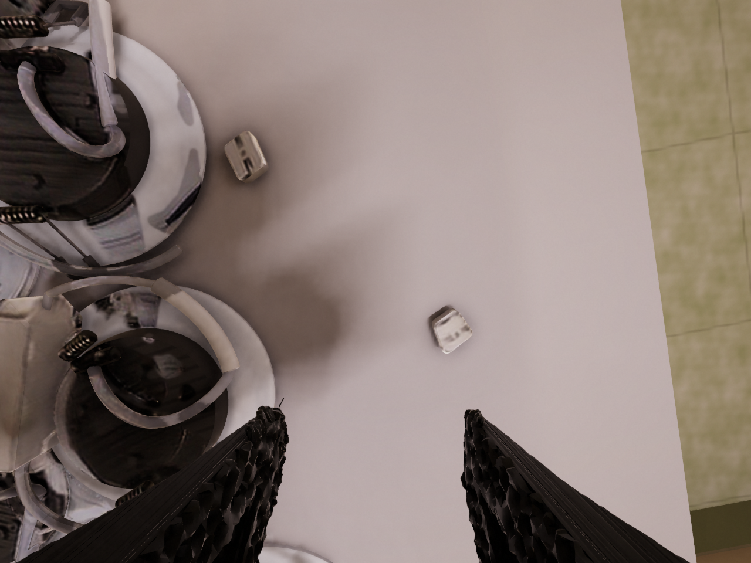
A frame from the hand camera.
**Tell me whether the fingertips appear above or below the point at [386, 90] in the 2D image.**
The fingertips appear below the point at [386, 90] in the 2D image.

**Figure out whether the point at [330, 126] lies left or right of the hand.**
It's left for the point at [330, 126].

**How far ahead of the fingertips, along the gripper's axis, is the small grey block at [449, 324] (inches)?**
3.7 in from the fingertips.

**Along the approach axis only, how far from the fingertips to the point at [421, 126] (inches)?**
Roughly 5.2 in.

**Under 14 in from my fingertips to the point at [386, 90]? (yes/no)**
yes

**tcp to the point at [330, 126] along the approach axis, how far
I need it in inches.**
The point at [330, 126]: 5.1 in.

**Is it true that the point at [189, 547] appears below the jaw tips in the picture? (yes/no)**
Yes.

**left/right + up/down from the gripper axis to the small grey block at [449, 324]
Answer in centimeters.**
Go 3.8 cm to the right and 1.7 cm down.

